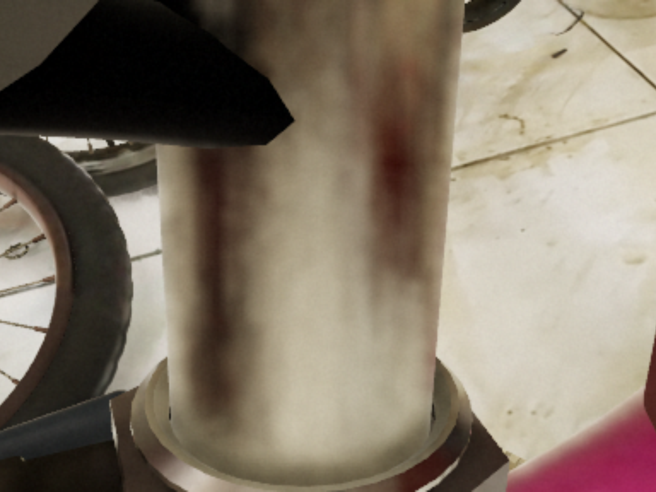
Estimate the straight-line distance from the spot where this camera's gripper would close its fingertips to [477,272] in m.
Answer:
0.684

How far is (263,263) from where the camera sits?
66mm

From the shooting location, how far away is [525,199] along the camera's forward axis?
81.6 cm

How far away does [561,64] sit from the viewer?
3.263 ft

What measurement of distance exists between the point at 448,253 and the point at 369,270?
2.349 ft

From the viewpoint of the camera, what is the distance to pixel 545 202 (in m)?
0.806

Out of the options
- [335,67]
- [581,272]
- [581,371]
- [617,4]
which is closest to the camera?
[335,67]

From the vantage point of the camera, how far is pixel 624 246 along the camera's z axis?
0.739 meters

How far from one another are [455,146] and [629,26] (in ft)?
0.902

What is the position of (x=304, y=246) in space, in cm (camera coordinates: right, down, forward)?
(-0.2, 0.0, 6.5)

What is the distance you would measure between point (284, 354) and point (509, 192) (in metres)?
0.778

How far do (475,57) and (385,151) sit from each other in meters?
1.014

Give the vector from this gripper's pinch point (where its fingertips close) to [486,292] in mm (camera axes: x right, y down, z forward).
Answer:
(120, 33, 652)

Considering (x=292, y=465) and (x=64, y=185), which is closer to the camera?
(x=292, y=465)

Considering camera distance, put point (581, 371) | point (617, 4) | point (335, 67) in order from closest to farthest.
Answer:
point (335, 67) → point (581, 371) → point (617, 4)

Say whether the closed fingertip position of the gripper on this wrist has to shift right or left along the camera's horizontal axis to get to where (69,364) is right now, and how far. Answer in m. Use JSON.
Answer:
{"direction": "left", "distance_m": 0.176}

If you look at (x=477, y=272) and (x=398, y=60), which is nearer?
(x=398, y=60)

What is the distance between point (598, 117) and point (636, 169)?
0.098 meters

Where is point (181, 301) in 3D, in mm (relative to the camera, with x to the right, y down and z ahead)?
(-11, 4, 72)

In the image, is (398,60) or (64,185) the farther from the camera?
(64,185)

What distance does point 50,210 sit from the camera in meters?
0.756

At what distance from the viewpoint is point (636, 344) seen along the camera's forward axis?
25.74 inches

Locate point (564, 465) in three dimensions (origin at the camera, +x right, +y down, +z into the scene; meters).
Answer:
(0.036, 0.034, 0.149)

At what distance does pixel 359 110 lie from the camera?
6.2 cm

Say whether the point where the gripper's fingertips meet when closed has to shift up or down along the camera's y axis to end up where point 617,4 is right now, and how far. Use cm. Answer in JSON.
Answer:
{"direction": "up", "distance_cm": 27.1}

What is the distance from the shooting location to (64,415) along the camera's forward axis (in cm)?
60.4

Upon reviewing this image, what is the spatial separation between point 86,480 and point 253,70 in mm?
47
